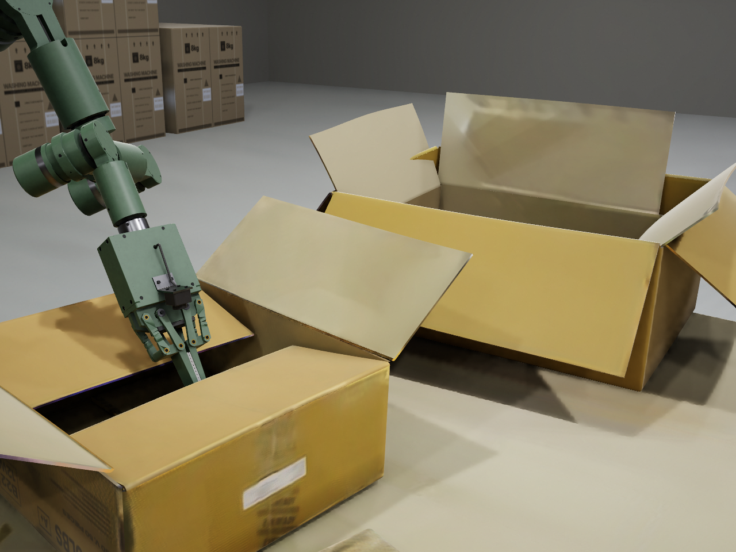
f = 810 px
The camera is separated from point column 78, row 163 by 100.3cm.
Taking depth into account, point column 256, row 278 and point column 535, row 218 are 72.7cm apart.
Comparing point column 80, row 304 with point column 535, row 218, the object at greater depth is point column 535, row 218.
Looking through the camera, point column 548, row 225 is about 165.8cm away.
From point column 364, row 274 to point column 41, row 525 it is 48.4cm.
